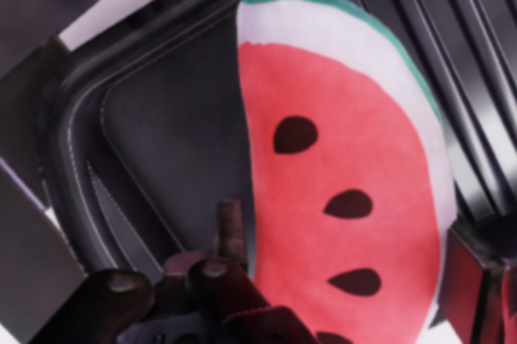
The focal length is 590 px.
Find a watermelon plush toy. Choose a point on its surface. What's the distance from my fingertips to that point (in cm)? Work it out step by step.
Where the fingertips would meet: at (328, 229), depth ≈ 17.0 cm
Watermelon plush toy: at (353, 144), depth ≈ 13.7 cm
Ahead = object depth - fingertip depth = 13.7 - 17.0 = -3.3 cm
Right of the fingertips ≈ -0.1 cm
Down from the fingertips ≈ -2.3 cm
Total distance = √(ahead² + right² + down²) = √((-3.3)² + (-0.1)² + (-2.3)²) = 4.0 cm
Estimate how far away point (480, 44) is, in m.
0.212
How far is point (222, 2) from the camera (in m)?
0.181
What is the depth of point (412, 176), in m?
0.141
